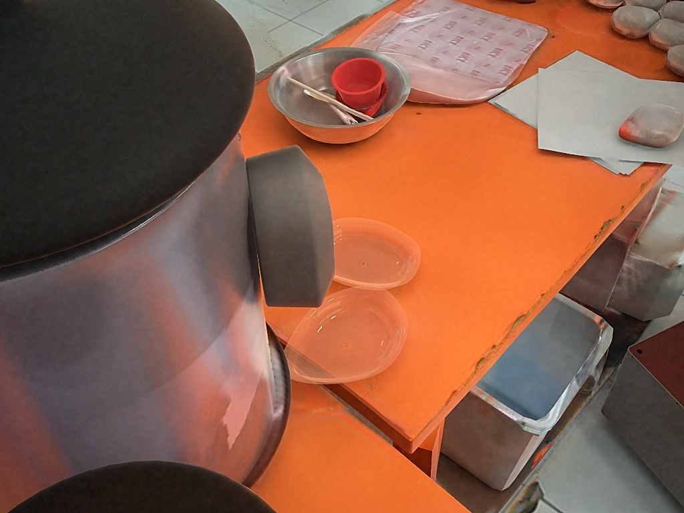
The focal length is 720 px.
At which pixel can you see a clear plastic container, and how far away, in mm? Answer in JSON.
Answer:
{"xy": [381, 341], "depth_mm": 917}

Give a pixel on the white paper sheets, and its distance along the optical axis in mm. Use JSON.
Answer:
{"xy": [570, 119], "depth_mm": 1226}

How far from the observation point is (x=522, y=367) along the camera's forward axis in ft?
5.390

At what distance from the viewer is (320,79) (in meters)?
1.288

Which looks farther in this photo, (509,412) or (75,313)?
(509,412)

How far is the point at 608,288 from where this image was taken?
185.8 cm

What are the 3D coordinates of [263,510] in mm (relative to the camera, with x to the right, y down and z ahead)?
(-51, 166, 471)

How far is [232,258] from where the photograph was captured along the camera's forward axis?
579 mm

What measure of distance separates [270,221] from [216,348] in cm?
11.5

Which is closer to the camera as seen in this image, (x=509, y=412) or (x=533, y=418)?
(x=509, y=412)

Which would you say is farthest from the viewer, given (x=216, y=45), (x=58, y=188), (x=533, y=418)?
(x=533, y=418)

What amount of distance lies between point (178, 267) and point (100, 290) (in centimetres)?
6.0

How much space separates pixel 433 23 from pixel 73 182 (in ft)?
3.900

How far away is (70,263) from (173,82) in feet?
0.431

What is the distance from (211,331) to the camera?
58.2 centimetres

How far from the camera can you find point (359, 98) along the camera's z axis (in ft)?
3.945

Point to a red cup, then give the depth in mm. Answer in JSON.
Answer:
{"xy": [362, 72], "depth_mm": 1251}

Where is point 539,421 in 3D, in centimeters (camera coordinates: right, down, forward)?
(35.1, 29.3, 128.1)

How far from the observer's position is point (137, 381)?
0.544 m

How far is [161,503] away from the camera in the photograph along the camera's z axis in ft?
1.522
